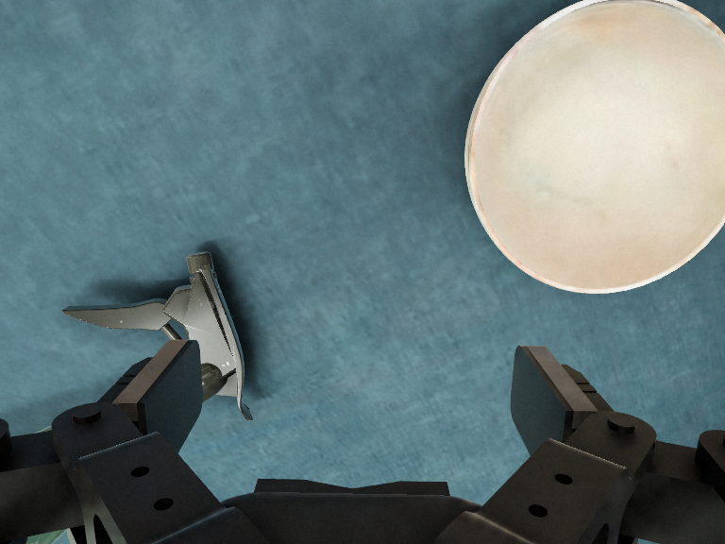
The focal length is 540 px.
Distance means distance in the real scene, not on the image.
Pixel (5, 487) from pixel (500, 507), distance? -> 8.4 cm.
More than 3 cm between the camera and pixel (500, 507)? Write 1 for yes and 0 for no. -> 1
Estimate how far from the lens pixel (576, 54) is. -> 24.6 cm.
Is the camera closer to pixel (59, 416) than to pixel (394, 40)? Write 1 for yes and 0 for no. -> 1
Depth estimate for pixel (5, 487), please. -> 9.5 cm.
What's the camera's distance to pixel (211, 260)? -> 26.7 cm.
